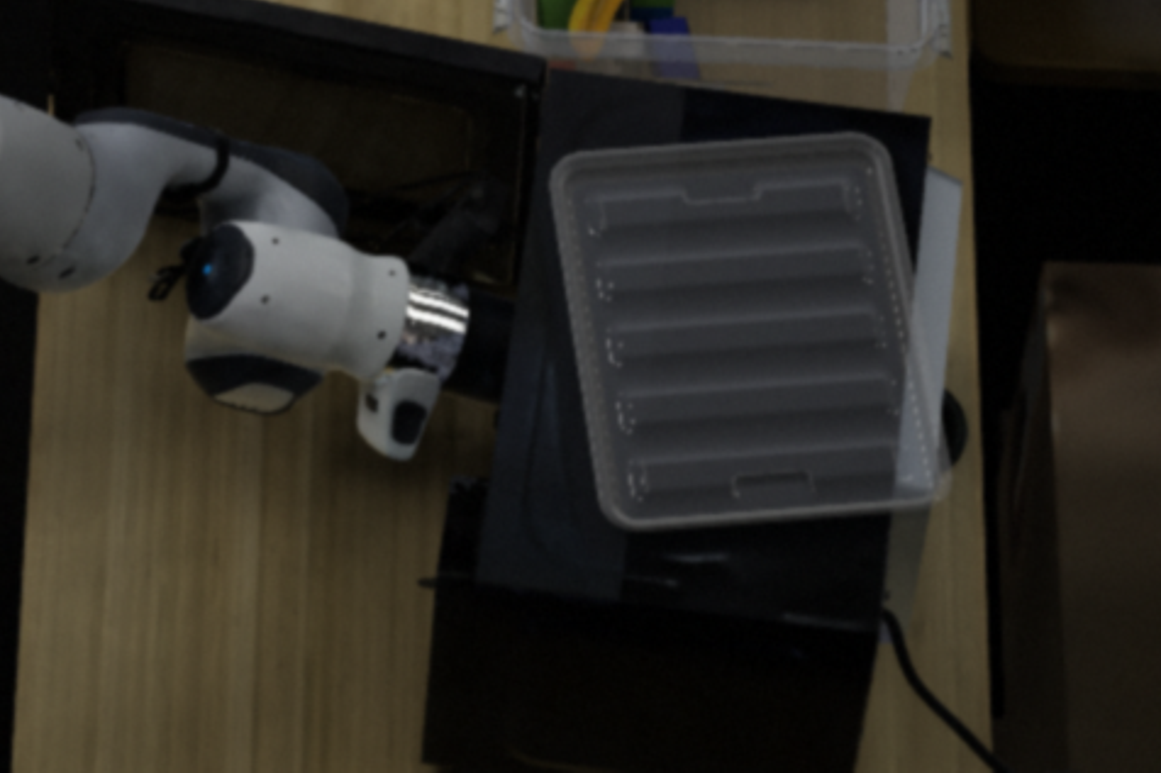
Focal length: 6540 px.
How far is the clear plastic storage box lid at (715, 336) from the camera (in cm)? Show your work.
Real span ≈ 23.8 cm
Endpoints: (576, 358), (919, 304)
Span in the image = √((919 - 576)² + (358 - 304)²) = 347 px
Depth = focal length · real span / span in the image = 6540 · 23.8 / 347 = 448.6 cm
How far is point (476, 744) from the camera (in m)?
4.44
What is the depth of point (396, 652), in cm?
454.2
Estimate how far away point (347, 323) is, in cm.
440.1
